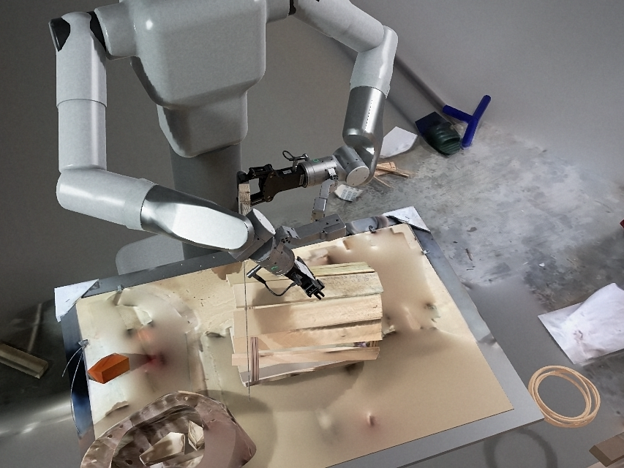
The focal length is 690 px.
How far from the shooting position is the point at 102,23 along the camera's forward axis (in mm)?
1264

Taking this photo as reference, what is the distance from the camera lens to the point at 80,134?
1230mm

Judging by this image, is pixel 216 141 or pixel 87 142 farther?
pixel 216 141

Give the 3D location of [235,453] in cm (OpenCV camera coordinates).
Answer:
(-14.7, 41.9, 131.9)

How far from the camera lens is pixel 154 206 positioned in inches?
46.36

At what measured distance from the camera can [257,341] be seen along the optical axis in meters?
1.359

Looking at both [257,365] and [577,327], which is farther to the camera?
[577,327]

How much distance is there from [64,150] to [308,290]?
51.8 cm

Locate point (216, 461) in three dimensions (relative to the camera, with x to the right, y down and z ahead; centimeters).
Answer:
(-17.9, 42.4, 128.6)

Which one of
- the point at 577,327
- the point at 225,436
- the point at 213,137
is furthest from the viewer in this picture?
the point at 577,327

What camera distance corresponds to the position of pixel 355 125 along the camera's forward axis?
155.7cm

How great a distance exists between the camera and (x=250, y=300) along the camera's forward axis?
1.373 m

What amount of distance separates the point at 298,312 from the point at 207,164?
0.422 m

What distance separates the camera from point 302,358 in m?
1.418

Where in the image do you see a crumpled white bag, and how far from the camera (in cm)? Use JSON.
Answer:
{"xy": [584, 335], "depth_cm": 224.8}

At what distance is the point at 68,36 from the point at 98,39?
0.053 meters

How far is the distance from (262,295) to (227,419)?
0.252 meters

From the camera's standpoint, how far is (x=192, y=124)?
146.7 centimetres
